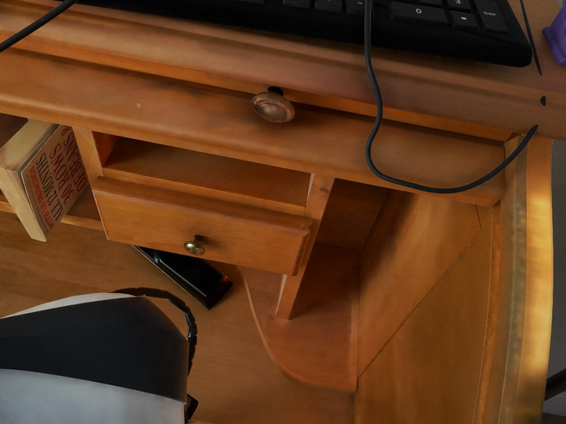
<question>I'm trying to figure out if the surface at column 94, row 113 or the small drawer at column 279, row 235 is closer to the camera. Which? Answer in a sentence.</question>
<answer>Between the small drawer at column 279, row 235 and the surface at column 94, row 113, the nearer to the camera turns out to be the surface at column 94, row 113.</answer>
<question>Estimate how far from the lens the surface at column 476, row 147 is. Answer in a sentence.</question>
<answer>The surface at column 476, row 147 appears at a camera distance of 288 mm.</answer>
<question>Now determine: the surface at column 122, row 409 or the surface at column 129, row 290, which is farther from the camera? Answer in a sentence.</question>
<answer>In terms of distance to the camera, between the surface at column 122, row 409 and the surface at column 129, row 290 the larger belongs to the surface at column 129, row 290.</answer>
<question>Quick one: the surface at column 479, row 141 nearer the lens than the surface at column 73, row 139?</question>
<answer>Yep.</answer>
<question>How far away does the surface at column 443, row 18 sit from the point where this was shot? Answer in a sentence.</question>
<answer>The surface at column 443, row 18 lies at roughly 264 mm from the camera.</answer>
